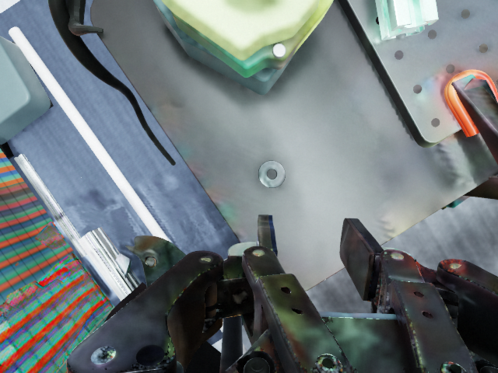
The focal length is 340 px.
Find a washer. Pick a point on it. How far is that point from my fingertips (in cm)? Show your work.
Where the fingertips would meet: at (304, 233), depth ~ 17.0 cm
Washer: at (271, 183), depth ~ 23.7 cm
Ahead = object depth - fingertip depth = 23.7 - 17.0 = 6.7 cm
Right of the fingertips ~ -1.2 cm
Down from the fingertips ~ -2.5 cm
Distance = sqrt(ahead**2 + right**2 + down**2) = sqrt(6.7**2 + (-1.2)**2 + (-2.5)**2) = 7.3 cm
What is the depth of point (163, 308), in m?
0.09
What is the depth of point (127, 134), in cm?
105.9
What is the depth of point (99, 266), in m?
1.01
